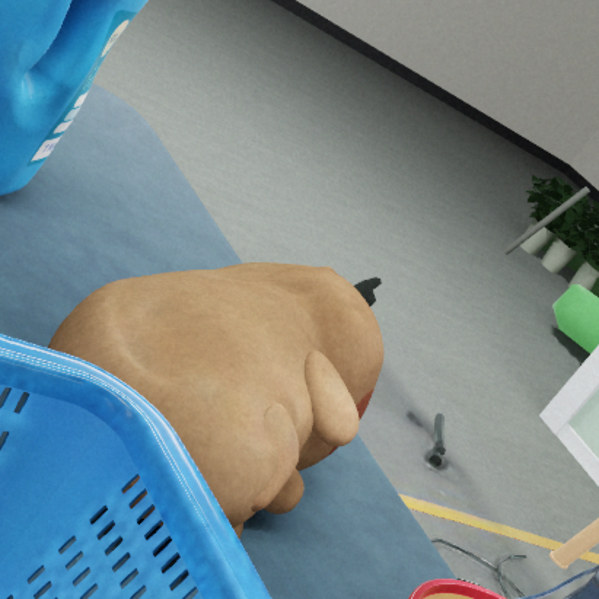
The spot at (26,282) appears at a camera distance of 73.6cm.
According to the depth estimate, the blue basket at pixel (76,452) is 45.3cm from the camera.
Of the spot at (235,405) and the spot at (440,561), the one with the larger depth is the spot at (440,561).
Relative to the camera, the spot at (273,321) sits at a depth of 64.8cm.
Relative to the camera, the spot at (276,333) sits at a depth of 64.3cm.
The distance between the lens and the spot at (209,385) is 57.8cm.
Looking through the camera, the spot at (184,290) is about 63.2cm away.
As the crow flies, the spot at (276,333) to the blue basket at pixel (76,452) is 20.5cm.
